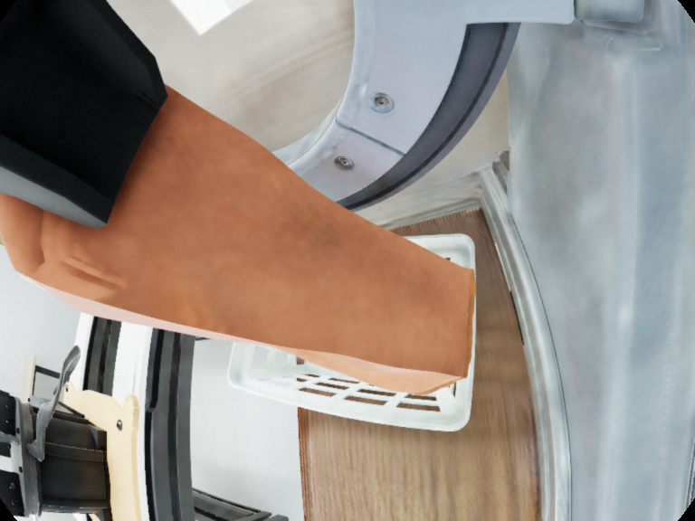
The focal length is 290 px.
Prompt: Estimate the distance that separates the orange cloth at pixel (268, 251) and the white plastic basket at pixel (461, 408).
(1) 32 mm
(2) 17 mm
(3) 61 mm
(4) 118 mm
Response: 4

Prompt: Estimate the distance that separates the point at (509, 477) and the point at (568, 129).
(1) 191 mm
(2) 25 mm
(3) 97 mm
(4) 49 mm
Response: 1

Prompt: Estimate the distance that separates the point at (385, 500) and the point at (558, 233).
(1) 389 mm
(2) 193 mm
Response: 2

Prompt: Estimate the distance that separates the point at (499, 71) and the point at (73, 353).
(1) 276 mm
(2) 2836 mm
(3) 599 mm
(4) 1304 mm
Response: 1

Prompt: Give me the range from the camera to the point at (558, 233).
(1) 96 mm
(2) 45 mm
Response: 1

Prompt: Is the white plastic basket at pixel (461, 408) more distant from the camera than 200 mm?
(1) Yes
(2) No
Response: 2

Prompt: Can you tell if the point at (385, 500) is closer to the camera than the orange cloth at pixel (268, 251)?
(1) Yes
(2) No
Response: 2

Prompt: Tell me how far into the scene the point at (499, 71) sits, measured from the camera.
(1) 90 mm
(2) 51 mm
Response: 2

